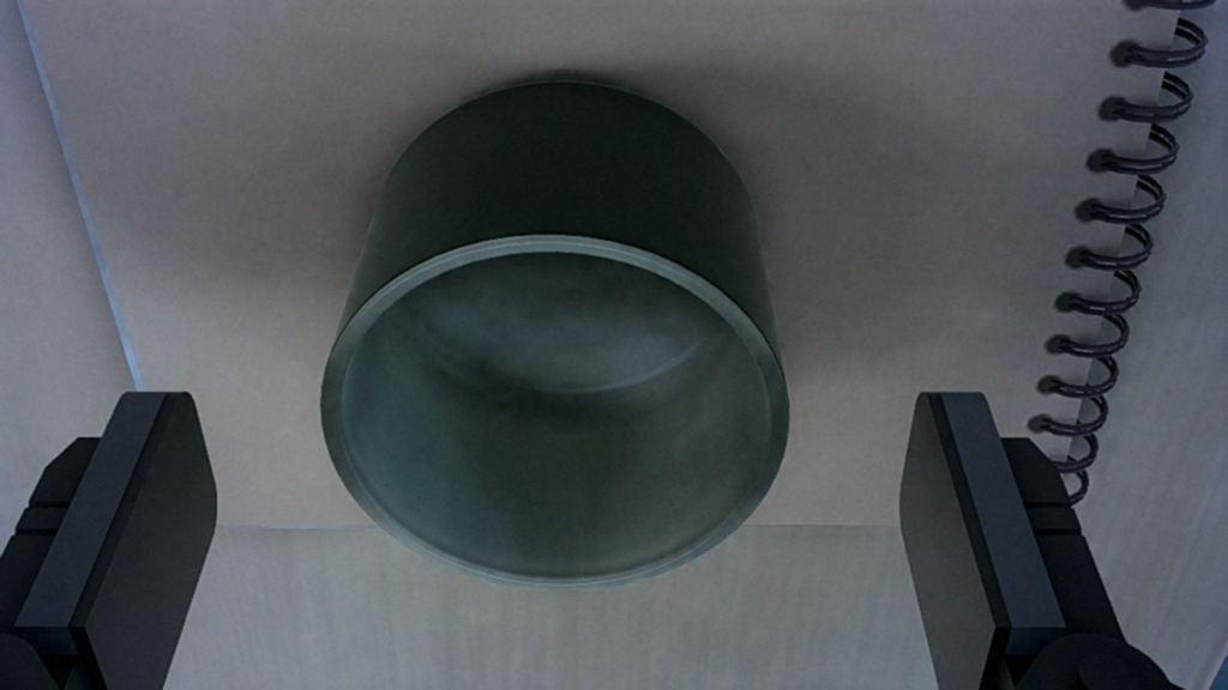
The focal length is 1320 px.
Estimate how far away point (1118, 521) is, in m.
0.24
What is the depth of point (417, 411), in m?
0.18
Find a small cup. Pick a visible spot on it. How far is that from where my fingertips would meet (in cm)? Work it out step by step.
Where the fingertips would meet: pixel (558, 415), depth ~ 16.3 cm
Small cup: pixel (511, 315), depth ~ 19.1 cm
Forward = object depth - fingertip depth = 19.1 - 16.3 = 2.8 cm
Right of the fingertips ~ -0.8 cm
Down from the fingertips ~ -1.3 cm
Total distance = sqrt(forward**2 + right**2 + down**2) = sqrt(2.8**2 + (-0.8)**2 + (-1.3)**2) = 3.2 cm
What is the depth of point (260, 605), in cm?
25.6
